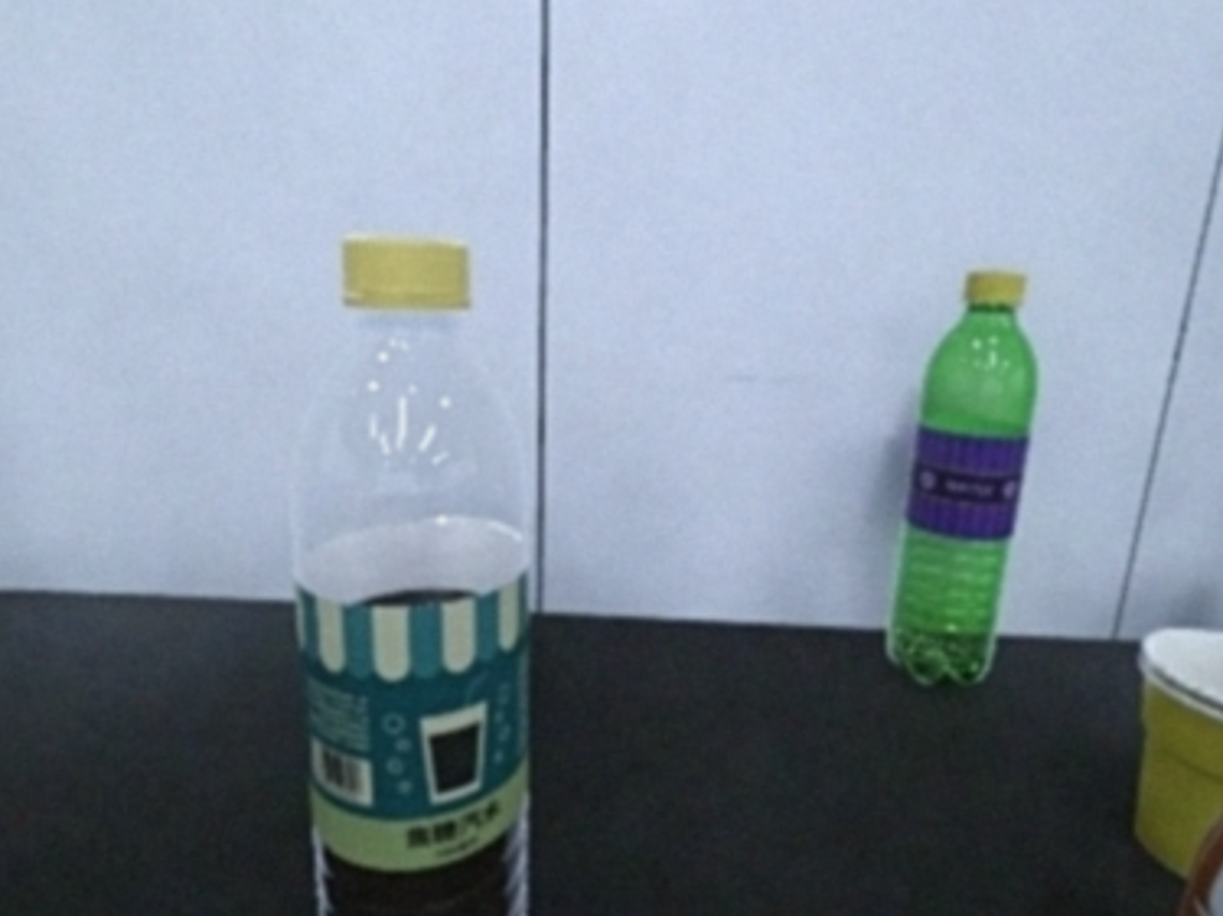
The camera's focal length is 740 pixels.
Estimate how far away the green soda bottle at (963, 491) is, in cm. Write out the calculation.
Physical size: about 22.0 cm
Endpoints: (937, 680), (991, 303)
Apparent size = sqrt((991 - 937)^2 + (680 - 303)^2) = 381 px
Depth = focal length * physical size / apparent size = 740 * 22.0 / 381 = 42.7 cm
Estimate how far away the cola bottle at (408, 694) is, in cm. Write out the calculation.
Physical size: about 5.8 cm
Endpoints: (303, 694), (528, 694)
Apparent size = 528 - 303 = 225 px
Depth = focal length * physical size / apparent size = 740 * 5.8 / 225 = 19.1 cm
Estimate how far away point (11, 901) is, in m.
0.276
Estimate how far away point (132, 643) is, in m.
0.460
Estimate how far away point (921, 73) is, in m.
0.435
